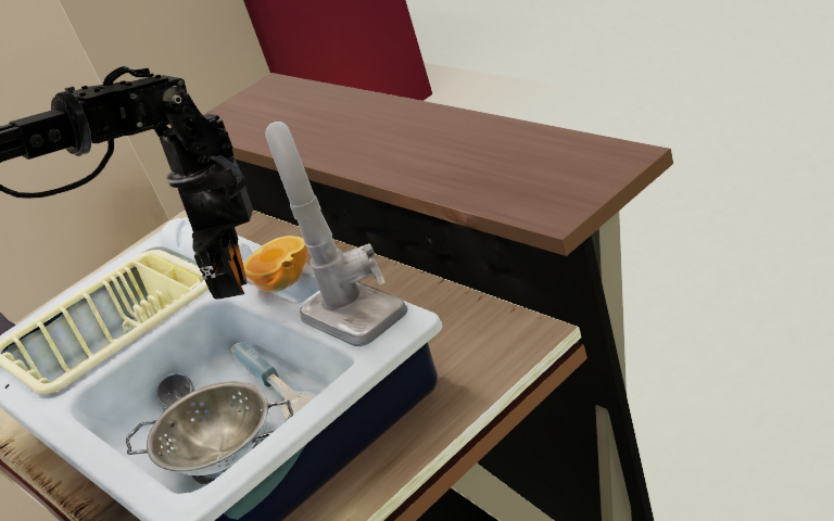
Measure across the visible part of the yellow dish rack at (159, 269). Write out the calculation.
Physical span ≈ 18.8 cm
Edges: (13, 376), (189, 263)
Span in the image = √((189 − 13)² + (376 − 263)²) = 209 px
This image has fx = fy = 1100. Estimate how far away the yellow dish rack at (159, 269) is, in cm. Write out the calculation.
Depth = focal length × physical span ÷ span in the image = 1100 × 18.8 ÷ 209 = 98.9 cm
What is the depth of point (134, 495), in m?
0.795
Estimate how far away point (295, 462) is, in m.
0.833
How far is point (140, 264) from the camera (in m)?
1.075
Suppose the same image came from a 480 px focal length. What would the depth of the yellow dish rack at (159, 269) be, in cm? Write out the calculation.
Depth = focal length × physical span ÷ span in the image = 480 × 18.8 ÷ 209 = 43.2 cm
